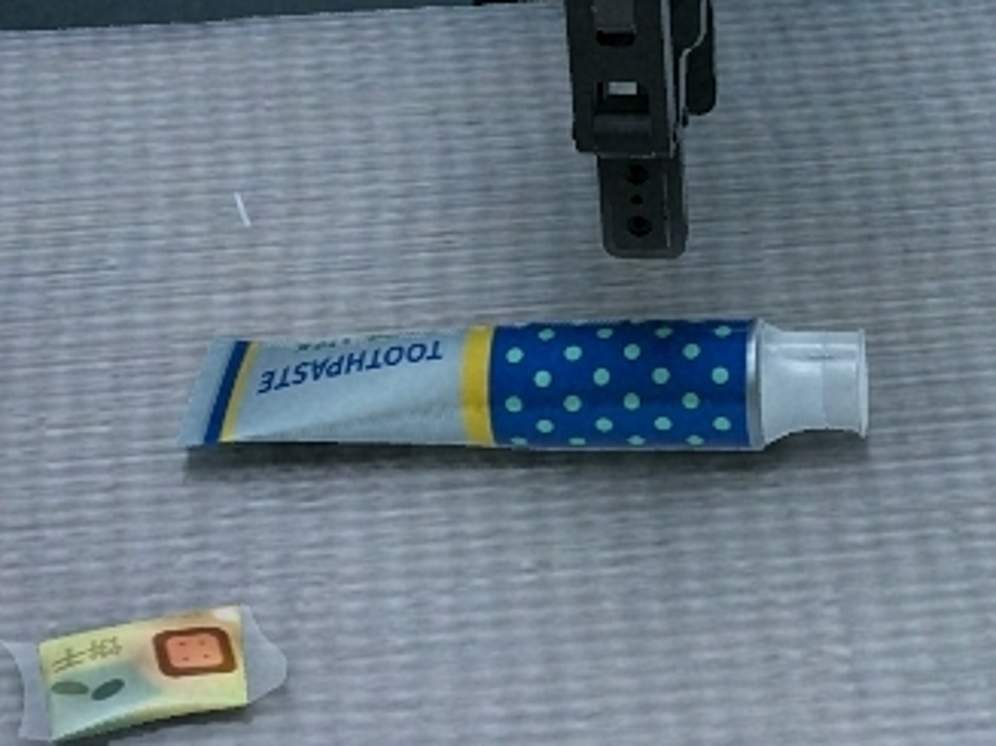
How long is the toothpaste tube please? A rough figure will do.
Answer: about 0.19 metres
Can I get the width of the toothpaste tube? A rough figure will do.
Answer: about 0.03 metres
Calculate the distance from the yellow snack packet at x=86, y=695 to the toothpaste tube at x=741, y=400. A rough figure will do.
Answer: about 0.20 metres
